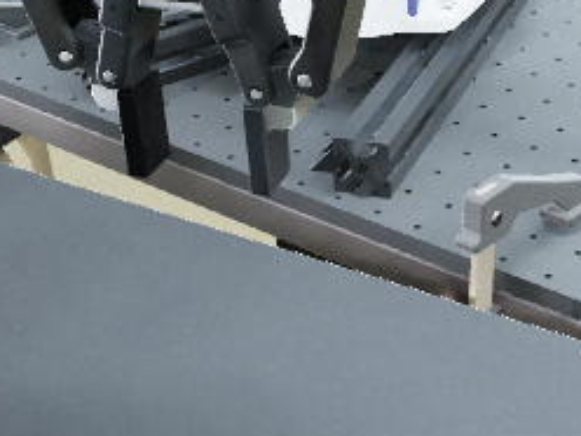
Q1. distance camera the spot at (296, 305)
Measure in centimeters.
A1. 88.0

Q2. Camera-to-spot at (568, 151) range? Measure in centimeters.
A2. 102.7

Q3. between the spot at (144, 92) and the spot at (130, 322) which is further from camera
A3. spot at (130, 322)

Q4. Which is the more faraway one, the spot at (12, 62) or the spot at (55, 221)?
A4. spot at (12, 62)

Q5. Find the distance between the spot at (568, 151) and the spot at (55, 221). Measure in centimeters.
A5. 32.8

